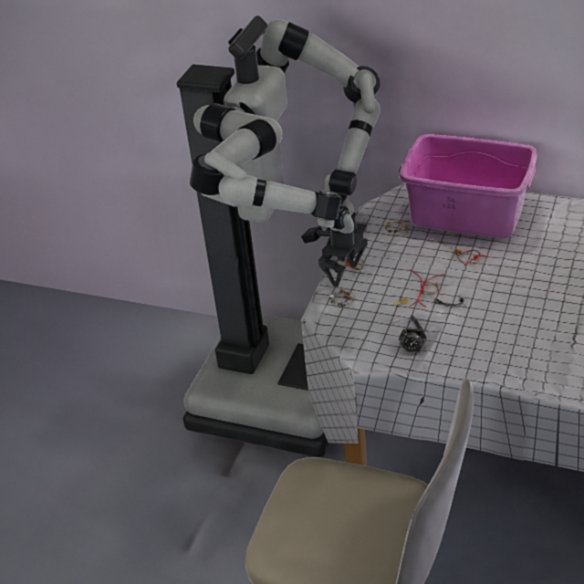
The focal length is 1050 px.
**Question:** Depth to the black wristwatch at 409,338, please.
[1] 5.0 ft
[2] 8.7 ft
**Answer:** [2] 8.7 ft

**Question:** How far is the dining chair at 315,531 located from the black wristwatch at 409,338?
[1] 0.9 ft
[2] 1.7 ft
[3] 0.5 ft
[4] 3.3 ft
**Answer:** [2] 1.7 ft

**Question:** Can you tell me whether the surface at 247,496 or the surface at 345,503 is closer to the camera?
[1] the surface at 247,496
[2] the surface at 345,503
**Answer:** [2] the surface at 345,503

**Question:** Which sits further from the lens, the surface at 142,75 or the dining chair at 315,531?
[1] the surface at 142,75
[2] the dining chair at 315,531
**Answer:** [1] the surface at 142,75

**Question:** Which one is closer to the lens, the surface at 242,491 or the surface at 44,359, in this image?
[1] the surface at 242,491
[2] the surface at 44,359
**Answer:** [1] the surface at 242,491

